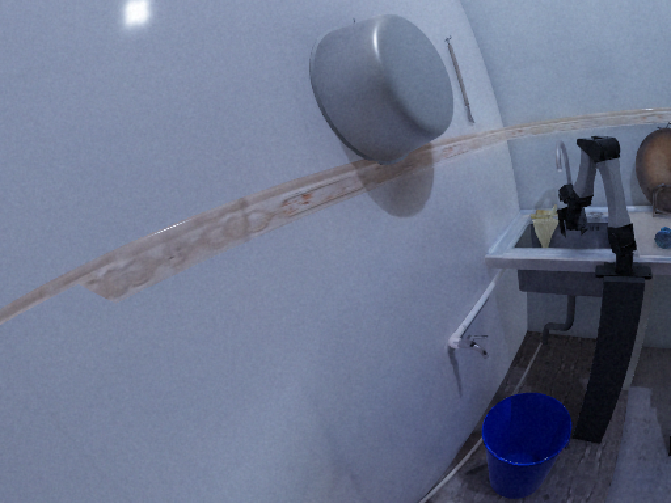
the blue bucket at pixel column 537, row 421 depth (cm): 84.8
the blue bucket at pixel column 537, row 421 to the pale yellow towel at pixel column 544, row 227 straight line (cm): 86.6
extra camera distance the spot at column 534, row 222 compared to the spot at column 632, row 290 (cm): 66.9
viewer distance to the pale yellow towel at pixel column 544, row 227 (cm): 121.0
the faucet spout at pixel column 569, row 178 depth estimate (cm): 105.4
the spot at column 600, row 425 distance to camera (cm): 73.1
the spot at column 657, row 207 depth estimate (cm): 79.2
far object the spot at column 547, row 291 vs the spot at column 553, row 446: spot at column 547, row 291
